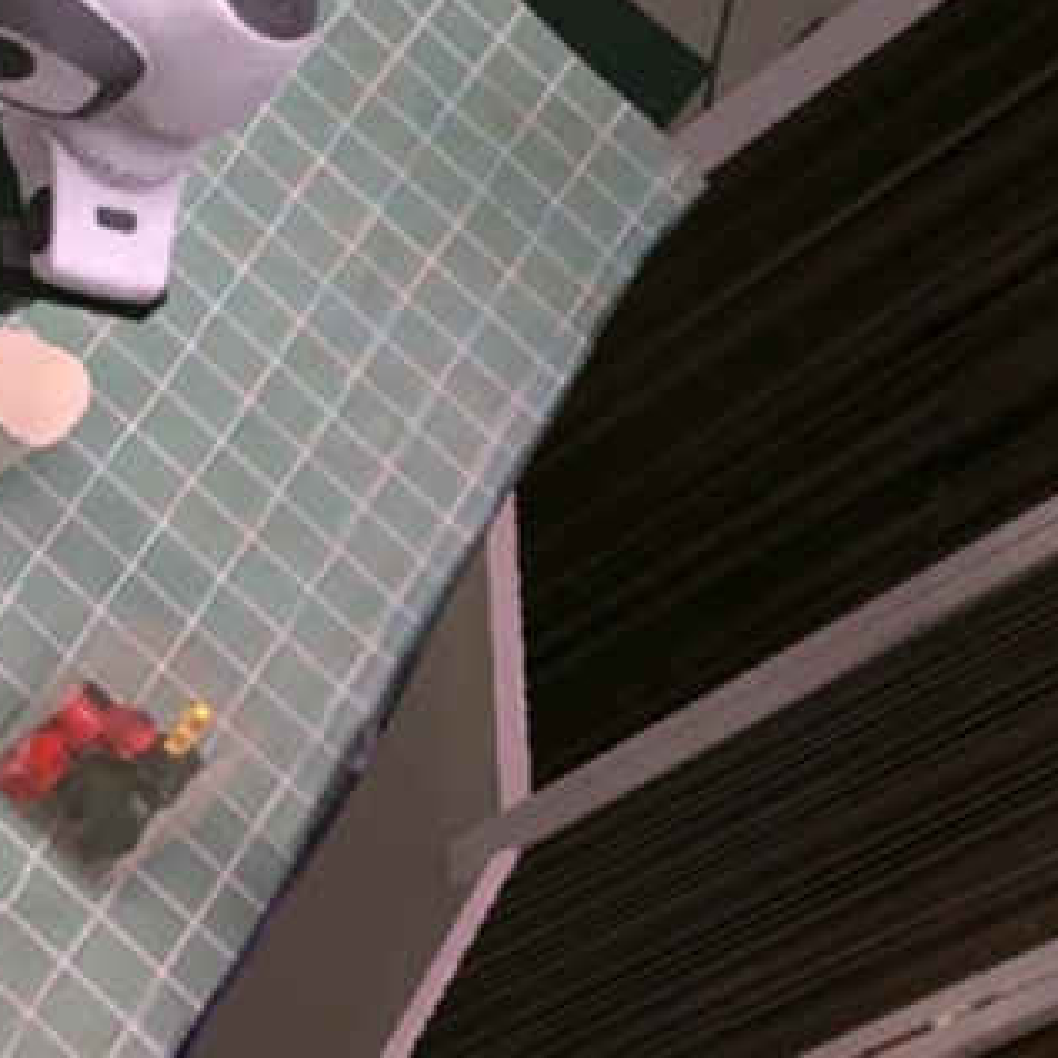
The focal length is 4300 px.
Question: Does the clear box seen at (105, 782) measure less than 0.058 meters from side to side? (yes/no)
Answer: no

